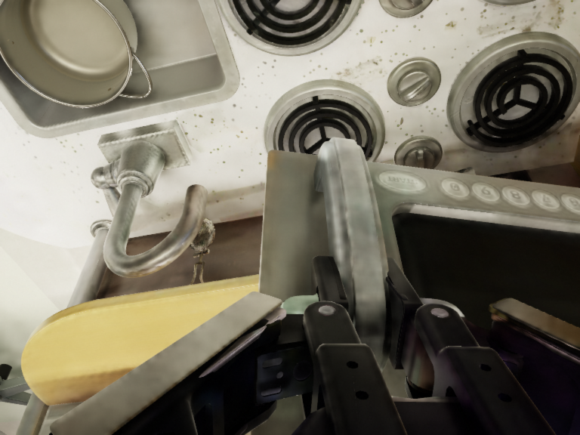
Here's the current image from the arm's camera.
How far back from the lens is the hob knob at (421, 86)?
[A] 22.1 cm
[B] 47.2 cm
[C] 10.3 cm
[B] 47.2 cm
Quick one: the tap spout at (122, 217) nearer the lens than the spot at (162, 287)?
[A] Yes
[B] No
[A] Yes
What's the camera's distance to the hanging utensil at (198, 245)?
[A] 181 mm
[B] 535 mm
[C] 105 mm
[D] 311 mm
[B] 535 mm
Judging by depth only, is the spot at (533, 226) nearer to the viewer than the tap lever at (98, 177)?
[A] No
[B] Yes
[B] Yes
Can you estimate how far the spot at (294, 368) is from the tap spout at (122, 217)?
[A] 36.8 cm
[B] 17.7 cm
[A] 36.8 cm
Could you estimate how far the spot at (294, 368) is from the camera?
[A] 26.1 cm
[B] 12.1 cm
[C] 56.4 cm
[B] 12.1 cm
